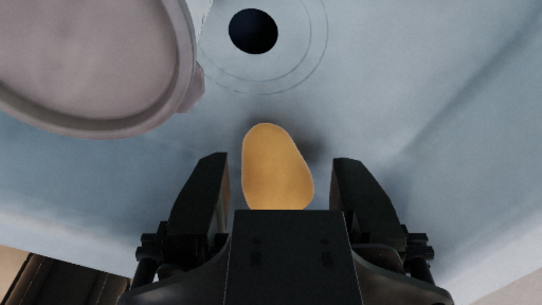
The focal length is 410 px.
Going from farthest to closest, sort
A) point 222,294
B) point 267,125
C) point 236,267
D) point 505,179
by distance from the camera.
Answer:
point 267,125 → point 505,179 → point 222,294 → point 236,267

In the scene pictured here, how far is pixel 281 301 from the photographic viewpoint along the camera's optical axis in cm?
8.2

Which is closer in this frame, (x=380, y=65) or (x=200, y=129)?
(x=380, y=65)

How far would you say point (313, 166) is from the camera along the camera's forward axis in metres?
0.204

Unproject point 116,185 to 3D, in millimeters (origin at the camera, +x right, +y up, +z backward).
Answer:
(-65, -14, -174)

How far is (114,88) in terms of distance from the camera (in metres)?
0.110

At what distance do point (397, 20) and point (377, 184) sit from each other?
0.059 meters

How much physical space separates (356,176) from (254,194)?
0.045m

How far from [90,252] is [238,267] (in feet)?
0.350

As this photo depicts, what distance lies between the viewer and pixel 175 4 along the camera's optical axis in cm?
8.7

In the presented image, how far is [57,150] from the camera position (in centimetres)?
17.3

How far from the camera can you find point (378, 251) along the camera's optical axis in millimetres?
123

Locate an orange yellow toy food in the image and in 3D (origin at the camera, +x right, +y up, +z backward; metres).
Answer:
[279,186], at (0.004, -0.014, -0.172)

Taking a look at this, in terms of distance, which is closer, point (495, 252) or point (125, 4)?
point (125, 4)

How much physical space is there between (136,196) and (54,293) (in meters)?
0.192

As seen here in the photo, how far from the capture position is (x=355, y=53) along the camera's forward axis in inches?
6.20

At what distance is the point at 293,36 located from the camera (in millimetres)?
156

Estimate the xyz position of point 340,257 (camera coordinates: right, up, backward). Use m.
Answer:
(0.015, -0.023, -0.091)
